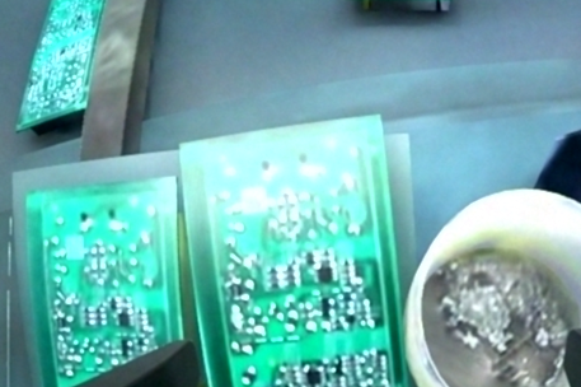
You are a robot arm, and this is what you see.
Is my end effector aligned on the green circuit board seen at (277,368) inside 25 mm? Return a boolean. false
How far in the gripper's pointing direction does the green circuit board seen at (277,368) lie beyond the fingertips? Around 73 mm to go.
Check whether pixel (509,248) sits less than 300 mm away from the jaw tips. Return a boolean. true
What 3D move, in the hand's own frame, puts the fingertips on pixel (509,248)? Move 74 mm to the right, 19 mm down and 146 mm forward.
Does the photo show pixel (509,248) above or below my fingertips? In the photo, pixel (509,248) is above the fingertips.
